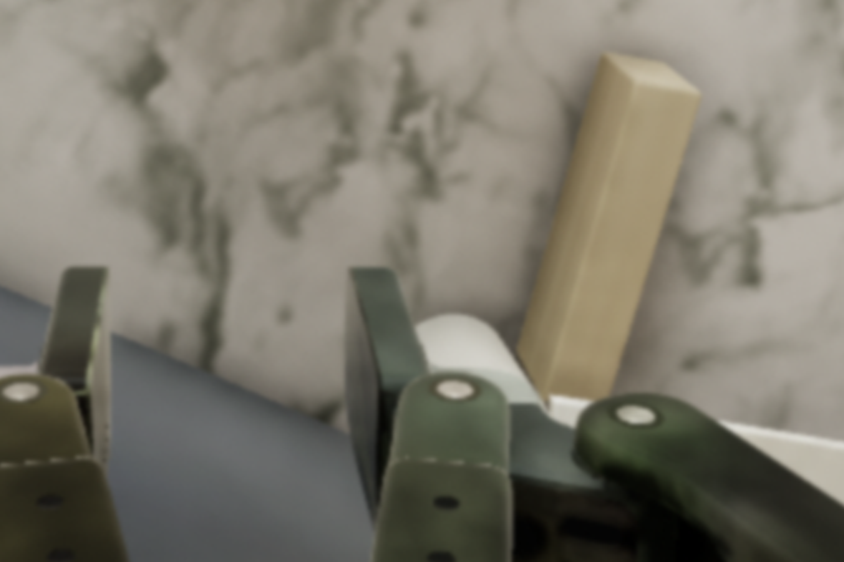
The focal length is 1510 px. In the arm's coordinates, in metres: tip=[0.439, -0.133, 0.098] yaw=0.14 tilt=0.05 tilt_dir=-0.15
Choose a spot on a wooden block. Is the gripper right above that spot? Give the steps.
Wooden block: pixel (578, 273)
Where the gripper would land: (198, 78)
Offset right in the picture ≈ 0.081 m
Offset up in the picture ≈ -0.039 m
Picture right, in the arm's axes = (cos(yaw), sin(yaw)) = (cos(0.14), sin(0.14)) = (0.990, 0.140)
Picture up, in the arm's axes = (-sin(yaw), cos(yaw)) = (-0.140, 0.990)
Move = offset right * picture right + offset up * picture up = 0.081 * (0.990, 0.140) + (-0.039) * (-0.140, 0.990) = (0.086, -0.027) m
Target = tip + move = (0.439, -0.133) + (0.086, -0.027) = (0.525, -0.160) m
Length of the move = sqrt(0.086^2 + (-0.027)^2) = 0.090 m
Lined up (within 0.02 m)? 0.090 >= 0.02, so no
